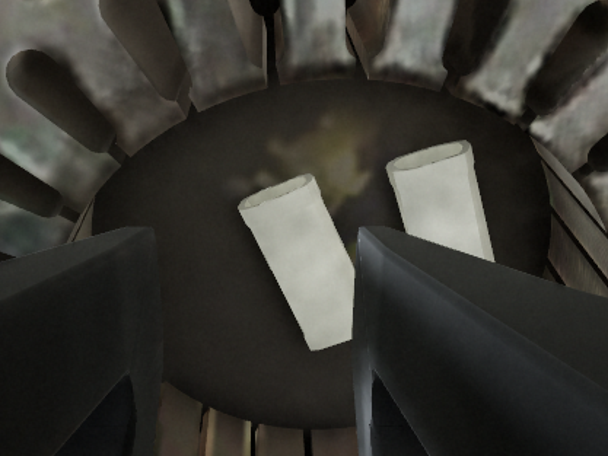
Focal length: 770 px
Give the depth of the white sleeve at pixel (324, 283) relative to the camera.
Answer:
About 0.129 m
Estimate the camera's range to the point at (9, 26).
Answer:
About 0.084 m
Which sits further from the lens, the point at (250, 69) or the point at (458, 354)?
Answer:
The point at (250, 69)
